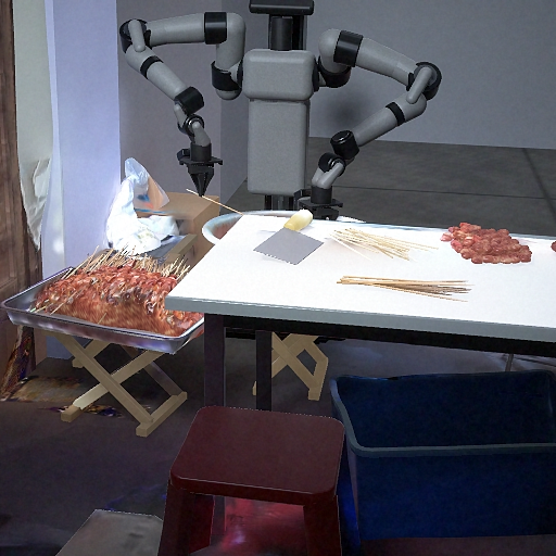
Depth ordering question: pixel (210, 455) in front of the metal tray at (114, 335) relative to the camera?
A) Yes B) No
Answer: A
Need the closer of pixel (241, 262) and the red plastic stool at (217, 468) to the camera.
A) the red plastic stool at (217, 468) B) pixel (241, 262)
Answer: A
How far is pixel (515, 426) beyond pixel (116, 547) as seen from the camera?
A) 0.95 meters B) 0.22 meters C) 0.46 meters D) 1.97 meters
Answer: C
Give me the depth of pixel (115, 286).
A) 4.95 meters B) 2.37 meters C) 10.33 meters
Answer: B
